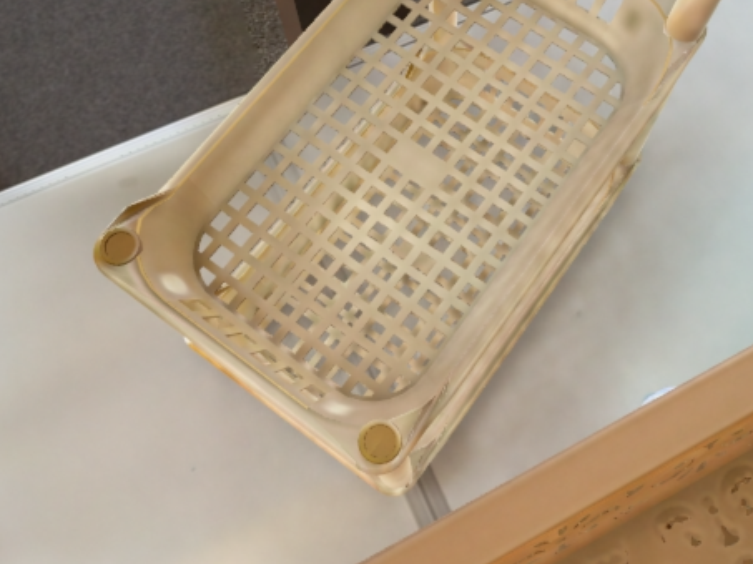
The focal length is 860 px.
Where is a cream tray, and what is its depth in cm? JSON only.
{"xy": [167, 278], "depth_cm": 40.7}
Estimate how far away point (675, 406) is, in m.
0.236
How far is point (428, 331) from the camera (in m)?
0.423
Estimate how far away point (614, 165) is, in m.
0.429
